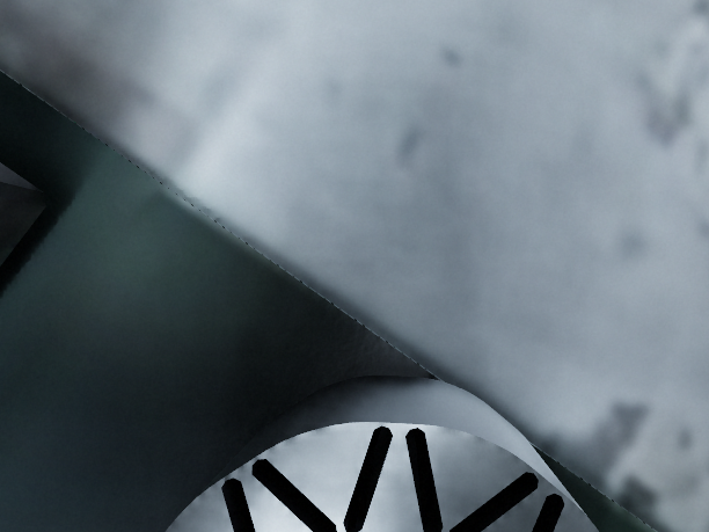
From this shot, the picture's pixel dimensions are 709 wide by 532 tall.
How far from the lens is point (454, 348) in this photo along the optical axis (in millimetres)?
124

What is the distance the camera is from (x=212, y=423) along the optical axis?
126 millimetres

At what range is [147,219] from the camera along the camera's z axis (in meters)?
0.128

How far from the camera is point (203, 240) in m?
0.127

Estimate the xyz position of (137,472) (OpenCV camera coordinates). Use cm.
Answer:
(-4.3, 4.2, 12.7)

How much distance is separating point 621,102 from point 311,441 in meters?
0.099

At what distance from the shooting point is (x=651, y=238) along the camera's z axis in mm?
121

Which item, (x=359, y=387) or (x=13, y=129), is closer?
(x=359, y=387)

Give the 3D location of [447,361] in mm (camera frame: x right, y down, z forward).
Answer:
(21, 21, 124)

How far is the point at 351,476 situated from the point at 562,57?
0.099 metres

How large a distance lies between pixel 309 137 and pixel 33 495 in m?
0.093

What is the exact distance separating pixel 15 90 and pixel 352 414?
0.103 metres

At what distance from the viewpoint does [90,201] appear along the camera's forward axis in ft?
0.424

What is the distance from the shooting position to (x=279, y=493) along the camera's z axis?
85mm

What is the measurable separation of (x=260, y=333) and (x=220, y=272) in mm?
15

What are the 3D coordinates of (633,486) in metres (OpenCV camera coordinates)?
(0.061, 0.048, 0.120)

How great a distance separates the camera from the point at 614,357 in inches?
4.76

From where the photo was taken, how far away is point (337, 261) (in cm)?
12.7

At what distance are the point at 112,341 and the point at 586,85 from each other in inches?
4.60
